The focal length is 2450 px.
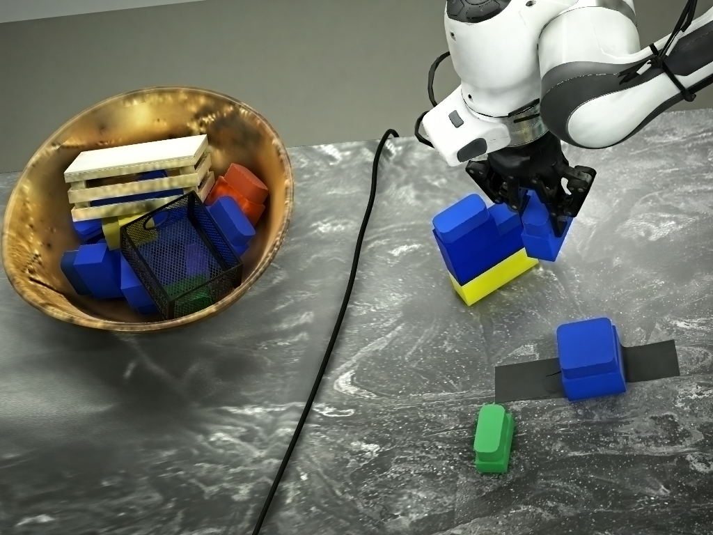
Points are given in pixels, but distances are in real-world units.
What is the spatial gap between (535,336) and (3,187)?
0.75 meters

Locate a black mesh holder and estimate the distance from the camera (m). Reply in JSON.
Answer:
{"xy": [171, 304], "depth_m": 2.764}

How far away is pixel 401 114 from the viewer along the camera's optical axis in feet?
14.01

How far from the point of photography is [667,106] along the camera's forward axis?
2264 millimetres

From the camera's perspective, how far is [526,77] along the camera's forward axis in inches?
91.97

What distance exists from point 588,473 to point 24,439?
26.22 inches

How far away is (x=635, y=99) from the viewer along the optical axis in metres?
2.24

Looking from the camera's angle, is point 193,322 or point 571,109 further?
point 193,322

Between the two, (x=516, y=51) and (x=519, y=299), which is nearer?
(x=516, y=51)

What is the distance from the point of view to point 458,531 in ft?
8.51

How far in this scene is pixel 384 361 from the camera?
2.75m

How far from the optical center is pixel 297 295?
2.84 meters

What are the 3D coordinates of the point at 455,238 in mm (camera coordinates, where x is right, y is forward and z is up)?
(108, 2676, 32)

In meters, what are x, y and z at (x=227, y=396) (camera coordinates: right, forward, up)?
(-0.146, 2.777, -0.146)

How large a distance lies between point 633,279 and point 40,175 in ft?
2.41

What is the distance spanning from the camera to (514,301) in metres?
2.75

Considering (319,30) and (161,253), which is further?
(319,30)

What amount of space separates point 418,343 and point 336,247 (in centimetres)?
18.1

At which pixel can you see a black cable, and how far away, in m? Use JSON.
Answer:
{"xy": [322, 368], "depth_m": 2.756}

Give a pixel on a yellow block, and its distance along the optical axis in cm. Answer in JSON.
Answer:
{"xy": [489, 278], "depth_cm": 275.1}

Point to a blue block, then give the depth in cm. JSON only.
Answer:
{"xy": [583, 367], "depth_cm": 260.5}
